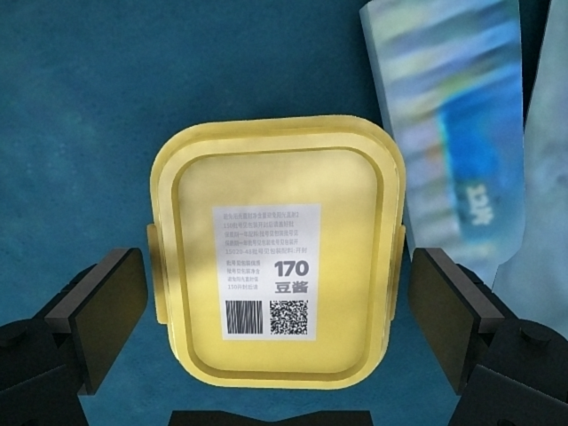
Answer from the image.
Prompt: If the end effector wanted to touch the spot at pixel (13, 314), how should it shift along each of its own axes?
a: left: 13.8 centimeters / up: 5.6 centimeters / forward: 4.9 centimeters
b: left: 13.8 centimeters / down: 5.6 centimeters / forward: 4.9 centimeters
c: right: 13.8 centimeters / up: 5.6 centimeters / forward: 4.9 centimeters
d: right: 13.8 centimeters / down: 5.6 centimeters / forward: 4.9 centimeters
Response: b

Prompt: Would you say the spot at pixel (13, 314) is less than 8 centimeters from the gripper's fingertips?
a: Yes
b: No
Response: b

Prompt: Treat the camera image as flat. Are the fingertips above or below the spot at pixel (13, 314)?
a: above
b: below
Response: a

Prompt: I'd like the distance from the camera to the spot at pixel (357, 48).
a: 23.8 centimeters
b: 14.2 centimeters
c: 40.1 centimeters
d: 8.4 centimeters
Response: b

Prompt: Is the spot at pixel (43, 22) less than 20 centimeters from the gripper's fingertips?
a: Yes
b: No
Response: a

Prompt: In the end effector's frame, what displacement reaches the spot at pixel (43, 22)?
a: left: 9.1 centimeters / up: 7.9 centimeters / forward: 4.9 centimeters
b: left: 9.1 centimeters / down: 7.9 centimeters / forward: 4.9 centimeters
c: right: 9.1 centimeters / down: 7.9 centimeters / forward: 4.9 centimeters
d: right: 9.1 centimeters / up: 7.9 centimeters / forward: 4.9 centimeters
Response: a

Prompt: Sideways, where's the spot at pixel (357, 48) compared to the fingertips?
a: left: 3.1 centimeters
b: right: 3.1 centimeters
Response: b

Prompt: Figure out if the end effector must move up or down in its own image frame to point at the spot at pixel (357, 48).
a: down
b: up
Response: b

